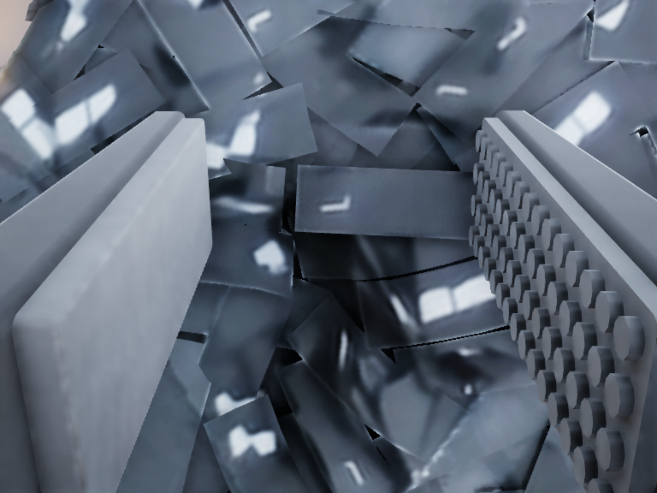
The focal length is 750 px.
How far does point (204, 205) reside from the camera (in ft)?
0.35

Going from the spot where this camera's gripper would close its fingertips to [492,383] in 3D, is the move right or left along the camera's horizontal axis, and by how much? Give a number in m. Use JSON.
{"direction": "right", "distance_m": 0.026}

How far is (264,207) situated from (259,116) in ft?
0.05

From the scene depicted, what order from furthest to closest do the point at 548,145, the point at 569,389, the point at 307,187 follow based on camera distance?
1. the point at 307,187
2. the point at 548,145
3. the point at 569,389

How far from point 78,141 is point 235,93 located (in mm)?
28

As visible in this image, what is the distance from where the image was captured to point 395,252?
0.12 meters

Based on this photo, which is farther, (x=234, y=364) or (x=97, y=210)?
(x=234, y=364)

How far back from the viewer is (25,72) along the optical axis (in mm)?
125

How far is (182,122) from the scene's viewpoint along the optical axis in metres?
0.10

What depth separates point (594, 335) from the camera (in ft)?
0.20

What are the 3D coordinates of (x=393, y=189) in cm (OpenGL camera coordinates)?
(1.1, 0.9, -12.2)

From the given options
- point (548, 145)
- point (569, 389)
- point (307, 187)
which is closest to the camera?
point (569, 389)

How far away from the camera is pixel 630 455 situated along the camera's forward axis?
2.13 inches

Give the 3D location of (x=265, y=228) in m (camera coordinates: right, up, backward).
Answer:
(-0.011, 0.003, -0.125)

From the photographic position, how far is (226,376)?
0.418 ft

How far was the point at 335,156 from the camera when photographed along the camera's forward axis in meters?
0.13

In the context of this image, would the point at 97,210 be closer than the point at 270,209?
Yes

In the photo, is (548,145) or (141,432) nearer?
(548,145)

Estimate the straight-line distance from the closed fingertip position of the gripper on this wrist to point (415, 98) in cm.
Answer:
2.3

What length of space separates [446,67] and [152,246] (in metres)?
0.07

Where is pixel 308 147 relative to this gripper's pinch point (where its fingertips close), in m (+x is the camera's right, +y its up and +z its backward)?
(-0.005, 0.007, -0.012)

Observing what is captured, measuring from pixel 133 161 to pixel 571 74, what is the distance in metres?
0.08

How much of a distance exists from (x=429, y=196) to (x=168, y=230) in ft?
0.17

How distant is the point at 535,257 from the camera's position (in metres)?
0.08

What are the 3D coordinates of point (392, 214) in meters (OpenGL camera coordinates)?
(0.010, 0.005, -0.122)

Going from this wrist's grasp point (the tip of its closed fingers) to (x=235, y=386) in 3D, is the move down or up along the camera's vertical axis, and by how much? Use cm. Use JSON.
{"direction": "down", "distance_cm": 3.3}
